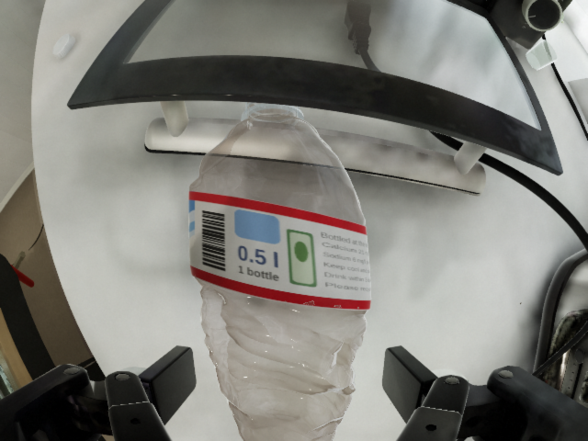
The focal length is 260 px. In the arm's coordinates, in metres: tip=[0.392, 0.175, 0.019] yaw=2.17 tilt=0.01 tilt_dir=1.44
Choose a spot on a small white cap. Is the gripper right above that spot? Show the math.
Small white cap: at (67, 45)
Going straight down, the gripper lands at: (288, 342)
Gap right in the image ≈ -0.230 m
Gap up in the image ≈ 0.249 m
Image right, in the arm's axes = (cos(yaw), sin(yaw)) = (cos(2.17), sin(2.17)) = (-0.564, 0.826)
Image up, in the arm's axes = (-sin(yaw), cos(yaw)) = (-0.826, -0.564)
Move = gap right × image right + gap up × image up = -0.230 × (-0.564, 0.826) + 0.249 × (-0.826, -0.564) = (-0.076, -0.330) m
Goal = tip + move = (0.392, 0.175) + (-0.076, -0.330) = (0.316, -0.155) m
Length of the move = √((-0.076)² + (-0.330)²) = 0.339 m
Lined up (within 0.02 m)? 0.339 ≥ 0.02, so no
